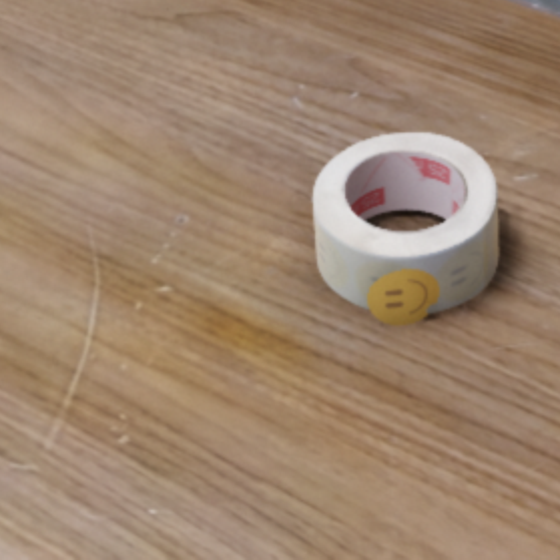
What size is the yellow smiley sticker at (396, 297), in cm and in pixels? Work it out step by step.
True size ≈ 2.5 cm
Edge pixels: (367, 297), (439, 297)
Size in the image = 439 - 367 = 72 px
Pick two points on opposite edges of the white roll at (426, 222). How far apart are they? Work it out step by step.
True size ≈ 6.3 cm
Edge pixels: (315, 222), (497, 222)
Size in the image = 497 - 315 = 182 px
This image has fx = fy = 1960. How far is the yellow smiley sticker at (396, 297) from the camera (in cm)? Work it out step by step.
Distance = focal length × true size / size in the image = 1960 × 2.5 / 72 = 68.1 cm
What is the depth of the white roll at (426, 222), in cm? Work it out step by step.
Distance = focal length × true size / size in the image = 1960 × 6.3 / 182 = 67.8 cm
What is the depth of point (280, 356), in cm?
68.8
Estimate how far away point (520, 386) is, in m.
0.662
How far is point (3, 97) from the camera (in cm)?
82.0
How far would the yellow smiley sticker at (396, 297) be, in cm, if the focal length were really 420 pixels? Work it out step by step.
Distance = focal length × true size / size in the image = 420 × 2.5 / 72 = 14.6 cm
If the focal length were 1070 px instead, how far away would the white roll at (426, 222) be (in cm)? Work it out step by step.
Distance = focal length × true size / size in the image = 1070 × 6.3 / 182 = 37.0 cm
